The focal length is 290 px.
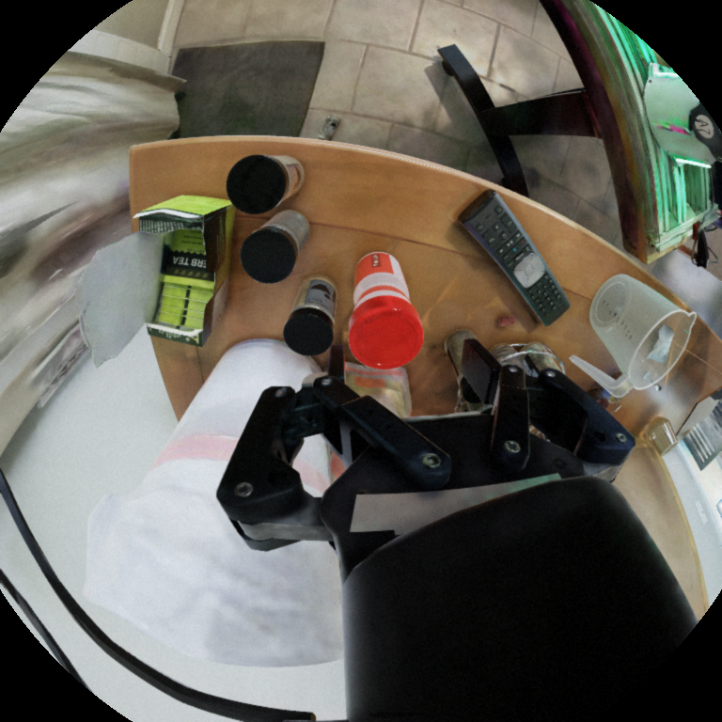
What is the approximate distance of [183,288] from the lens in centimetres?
26.6

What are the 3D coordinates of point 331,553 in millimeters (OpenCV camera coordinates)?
(-24, 158, 206)

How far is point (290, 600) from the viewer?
13.7cm

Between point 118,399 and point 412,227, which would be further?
point 118,399

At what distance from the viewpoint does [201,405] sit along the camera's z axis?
0.850 ft

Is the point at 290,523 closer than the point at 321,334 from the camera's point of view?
Yes

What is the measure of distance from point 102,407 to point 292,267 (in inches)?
26.53

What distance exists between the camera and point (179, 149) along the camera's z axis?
0.207m

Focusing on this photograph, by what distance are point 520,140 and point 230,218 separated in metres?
1.217

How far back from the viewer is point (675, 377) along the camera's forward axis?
1.446 feet

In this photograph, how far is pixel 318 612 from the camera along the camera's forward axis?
0.147 metres

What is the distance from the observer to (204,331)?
0.263 m

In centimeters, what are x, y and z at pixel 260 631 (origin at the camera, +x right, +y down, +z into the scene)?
(-5.6, 15.0, 10.8)

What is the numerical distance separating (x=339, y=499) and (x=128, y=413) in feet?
2.338

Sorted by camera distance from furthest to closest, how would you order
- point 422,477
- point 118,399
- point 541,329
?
point 118,399
point 541,329
point 422,477

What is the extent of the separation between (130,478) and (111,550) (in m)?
0.431

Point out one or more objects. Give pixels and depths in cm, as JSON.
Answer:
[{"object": "green tea box", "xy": [138, 284], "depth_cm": 21.2}, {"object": "clear glass", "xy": [655, 431], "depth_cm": 51.2}, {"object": "plastic measuring pitcher", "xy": [629, 311], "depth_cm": 24.9}, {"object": "jar", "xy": [320, 287], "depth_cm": 28.5}, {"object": "dark remote", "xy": [514, 256], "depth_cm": 26.8}]

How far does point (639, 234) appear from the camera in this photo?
1.168ft
